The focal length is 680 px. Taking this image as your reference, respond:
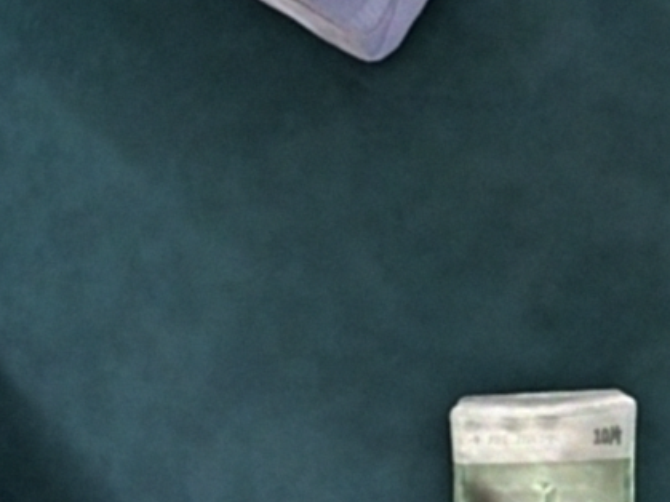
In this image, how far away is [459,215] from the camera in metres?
0.209

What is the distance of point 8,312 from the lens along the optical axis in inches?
10.12

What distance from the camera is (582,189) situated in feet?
0.652

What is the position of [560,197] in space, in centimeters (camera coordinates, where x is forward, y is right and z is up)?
(20.1, 6.9, 1.6)

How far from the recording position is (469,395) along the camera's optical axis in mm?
207

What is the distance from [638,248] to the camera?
19.4cm

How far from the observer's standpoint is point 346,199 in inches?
8.63

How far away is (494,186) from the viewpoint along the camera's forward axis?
0.206 m

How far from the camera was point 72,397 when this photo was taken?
0.248 metres

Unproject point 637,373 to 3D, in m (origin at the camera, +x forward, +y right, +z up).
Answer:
(0.193, 0.092, -0.040)

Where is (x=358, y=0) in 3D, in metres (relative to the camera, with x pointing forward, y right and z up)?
(0.171, 0.005, 0.066)

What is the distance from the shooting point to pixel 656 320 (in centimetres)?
19.2
